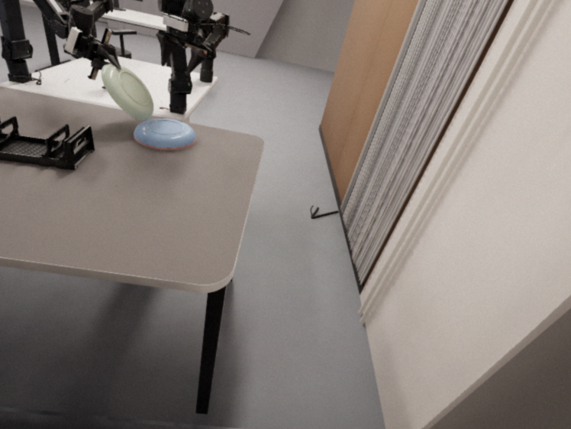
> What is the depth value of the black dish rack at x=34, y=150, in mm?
806 millimetres
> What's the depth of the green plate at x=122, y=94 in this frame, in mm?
907 millimetres
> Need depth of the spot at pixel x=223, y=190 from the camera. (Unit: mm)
851 millimetres
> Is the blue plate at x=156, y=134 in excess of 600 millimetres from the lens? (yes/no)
yes
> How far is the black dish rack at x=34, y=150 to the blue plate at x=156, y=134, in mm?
315 millimetres
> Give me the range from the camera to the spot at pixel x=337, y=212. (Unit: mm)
2237 millimetres
